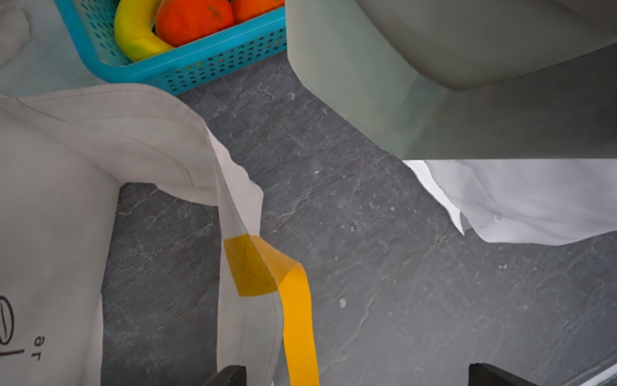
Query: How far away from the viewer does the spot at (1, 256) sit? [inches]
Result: Estimated at 9.3 inches.
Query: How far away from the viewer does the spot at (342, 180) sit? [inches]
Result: Estimated at 14.8 inches.
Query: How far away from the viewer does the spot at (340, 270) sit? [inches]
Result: Estimated at 13.8 inches.
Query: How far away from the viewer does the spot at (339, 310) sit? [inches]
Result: Estimated at 13.5 inches.
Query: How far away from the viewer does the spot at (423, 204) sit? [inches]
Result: Estimated at 14.8 inches.
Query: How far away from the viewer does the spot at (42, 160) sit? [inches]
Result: Estimated at 10.1 inches.
